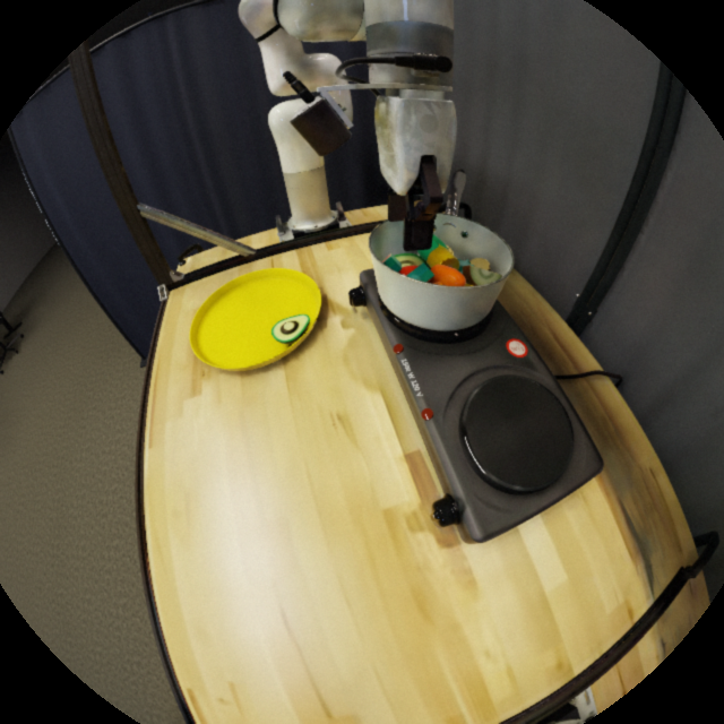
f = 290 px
<question>What is the depth value of the electric stove at (473,411)? [centimeters] Reply in plain English.</question>
<answer>The camera is 28.8 centimetres from the electric stove at (473,411).</answer>
<question>Hey, which is nearer the camera, the yellow round plate at (252,313) or the green avocado at (293,330)? Reply in plain English.</question>
<answer>the green avocado</answer>
<question>For this image, is the point at (120,207) less than 85 centimetres away from the camera? Answer yes or no.</question>
<answer>Yes</answer>
<question>I'm trying to figure out if the point at (111,395) or the point at (455,476) is closer to the camera. Which? Reply in plain English.</question>
<answer>The point at (455,476) is closer.</answer>
<question>Need depth of the point at (467,437) from the camera. [centimeters] Reply in plain English.</question>
<answer>Maybe 27.2 centimetres.</answer>
<question>Is the point at (108,171) nearer the camera than the point at (220,589), or is it the reverse? Reply in plain English.</question>
<answer>I'd say the point at (220,589).</answer>
